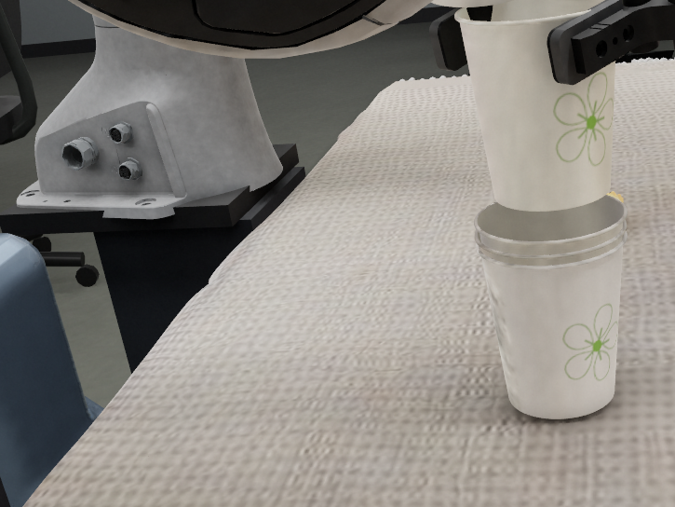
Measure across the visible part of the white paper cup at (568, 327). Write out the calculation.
True span ≈ 5.7 cm
Opposite edges: (496, 333), (618, 323)
Span in pixels = sqrt((618 - 496)^2 + (333 - 323)^2) = 122 px
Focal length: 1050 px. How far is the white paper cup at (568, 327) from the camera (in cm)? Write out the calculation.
Distance from the camera = focal length * true span / span in pixels = 1050 * 5.7 / 122 = 49.1 cm
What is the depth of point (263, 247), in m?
0.767
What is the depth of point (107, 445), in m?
0.528
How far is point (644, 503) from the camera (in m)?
0.435
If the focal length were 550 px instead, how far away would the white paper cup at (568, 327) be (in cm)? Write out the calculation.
Distance from the camera = focal length * true span / span in pixels = 550 * 5.7 / 122 = 25.7 cm
